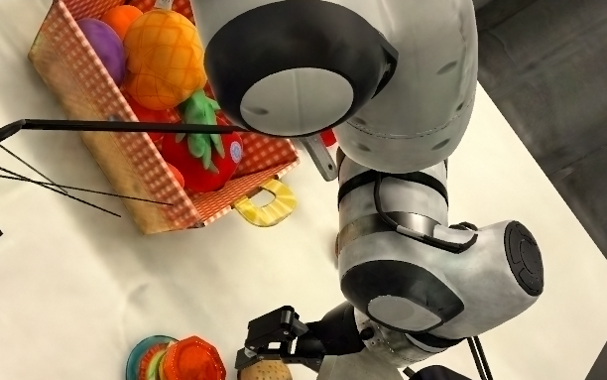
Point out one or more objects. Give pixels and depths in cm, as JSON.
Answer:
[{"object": "red octagonal disc", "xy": [195, 359], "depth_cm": 135.8}]

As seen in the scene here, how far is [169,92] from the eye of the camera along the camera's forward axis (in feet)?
4.660

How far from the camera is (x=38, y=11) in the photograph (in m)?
1.482

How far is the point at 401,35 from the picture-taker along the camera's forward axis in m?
0.928

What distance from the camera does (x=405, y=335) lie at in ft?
4.269

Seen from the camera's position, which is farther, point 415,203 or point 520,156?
point 520,156

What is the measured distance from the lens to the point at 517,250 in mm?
1234

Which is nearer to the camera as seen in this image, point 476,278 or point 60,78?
point 476,278

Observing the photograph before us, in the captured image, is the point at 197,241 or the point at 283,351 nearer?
the point at 283,351

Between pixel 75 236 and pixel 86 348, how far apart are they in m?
0.114

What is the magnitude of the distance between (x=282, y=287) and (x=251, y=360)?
15.1cm

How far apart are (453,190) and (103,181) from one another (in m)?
0.552

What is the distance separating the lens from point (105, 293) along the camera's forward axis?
139.5 cm

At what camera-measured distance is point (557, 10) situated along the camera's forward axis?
2354mm

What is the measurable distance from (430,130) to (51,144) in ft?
1.773

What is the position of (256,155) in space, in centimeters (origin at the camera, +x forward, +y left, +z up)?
(152.3, 5.0, 3.7)

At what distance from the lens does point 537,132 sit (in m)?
2.469

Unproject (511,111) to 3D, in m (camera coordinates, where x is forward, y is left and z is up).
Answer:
(2.519, -0.361, 0.136)
